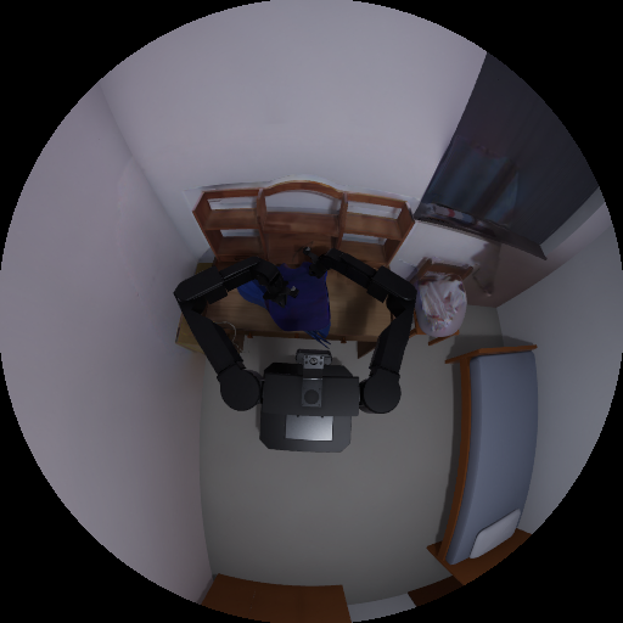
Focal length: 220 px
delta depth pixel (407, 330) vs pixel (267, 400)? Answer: 12 centimeters
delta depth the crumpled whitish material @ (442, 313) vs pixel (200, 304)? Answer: 58 centimeters
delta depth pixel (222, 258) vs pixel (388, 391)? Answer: 55 centimeters
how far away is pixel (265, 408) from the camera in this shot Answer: 53 centimeters
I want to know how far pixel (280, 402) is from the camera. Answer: 54 centimeters
